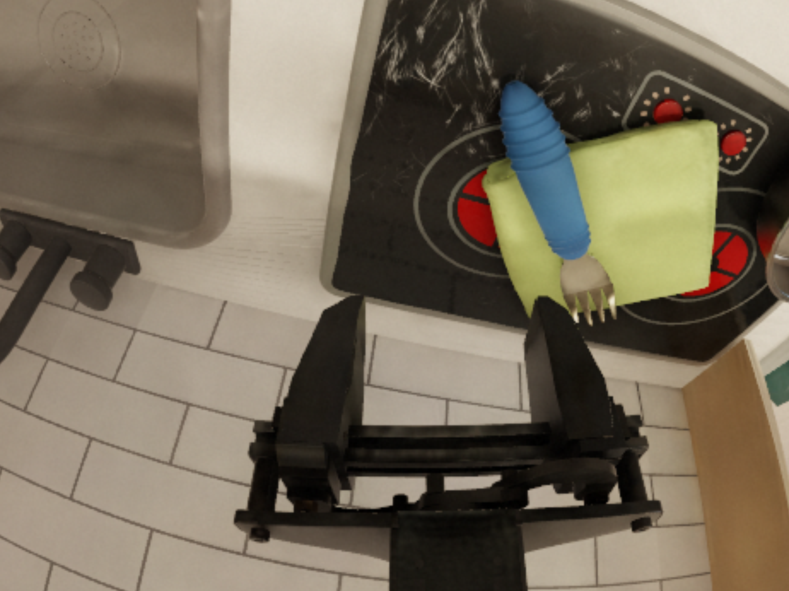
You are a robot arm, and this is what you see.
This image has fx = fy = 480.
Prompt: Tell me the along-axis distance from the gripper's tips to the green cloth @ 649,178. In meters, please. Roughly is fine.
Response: In the pointing direction, the distance still to close between the jaws and the green cloth @ 649,178 is 0.06 meters.

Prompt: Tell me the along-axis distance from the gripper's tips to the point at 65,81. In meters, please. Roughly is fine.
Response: In the pointing direction, the distance still to close between the jaws and the point at 65,81 is 0.15 meters.

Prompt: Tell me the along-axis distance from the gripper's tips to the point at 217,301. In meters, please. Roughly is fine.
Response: In the pointing direction, the distance still to close between the jaws and the point at 217,301 is 0.10 meters.

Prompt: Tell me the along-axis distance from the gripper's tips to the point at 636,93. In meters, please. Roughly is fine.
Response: In the pointing direction, the distance still to close between the jaws and the point at 636,93 is 0.07 meters.

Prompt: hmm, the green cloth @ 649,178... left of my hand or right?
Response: Horizontally, the green cloth @ 649,178 is offset from the gripper to the right.

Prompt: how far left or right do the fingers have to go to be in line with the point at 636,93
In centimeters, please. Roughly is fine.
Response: The lateral offset of the point at 636,93 from the gripper fingertips is 7 centimeters right.

